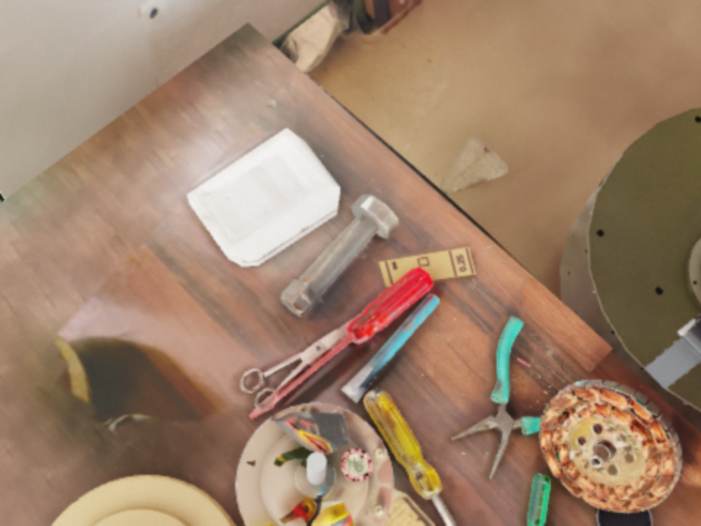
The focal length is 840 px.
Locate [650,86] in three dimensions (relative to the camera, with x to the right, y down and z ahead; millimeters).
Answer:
(687, -403, 1928)

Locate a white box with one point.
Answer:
[269, 208]

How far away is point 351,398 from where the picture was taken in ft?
2.76

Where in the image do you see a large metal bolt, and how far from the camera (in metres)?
[298,294], 0.852 metres

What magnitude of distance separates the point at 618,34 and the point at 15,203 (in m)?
1.53

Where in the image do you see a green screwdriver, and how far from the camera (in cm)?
(541, 509), 80.3 cm

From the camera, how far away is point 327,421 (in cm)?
73.7

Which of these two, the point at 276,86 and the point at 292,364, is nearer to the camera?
the point at 292,364

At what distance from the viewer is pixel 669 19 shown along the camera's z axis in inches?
78.85

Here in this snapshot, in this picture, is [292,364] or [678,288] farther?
[678,288]

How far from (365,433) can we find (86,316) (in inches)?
12.54

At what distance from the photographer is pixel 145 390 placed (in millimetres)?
842

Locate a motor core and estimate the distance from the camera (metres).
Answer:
(593, 434), 0.784 metres

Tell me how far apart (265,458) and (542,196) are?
1193mm

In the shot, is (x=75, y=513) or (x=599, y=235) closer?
(x=75, y=513)

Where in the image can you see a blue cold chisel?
(362, 383)

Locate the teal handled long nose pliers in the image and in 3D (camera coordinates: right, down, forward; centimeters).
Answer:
(506, 428), at (15.4, 16.5, 83.5)

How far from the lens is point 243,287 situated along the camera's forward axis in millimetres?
889

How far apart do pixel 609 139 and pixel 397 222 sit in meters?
1.13

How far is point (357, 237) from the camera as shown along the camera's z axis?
880mm

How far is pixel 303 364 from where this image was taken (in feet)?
2.80

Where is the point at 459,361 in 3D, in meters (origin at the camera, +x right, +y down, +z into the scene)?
(0.113, 0.102, 0.870)

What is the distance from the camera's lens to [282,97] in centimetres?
98.0
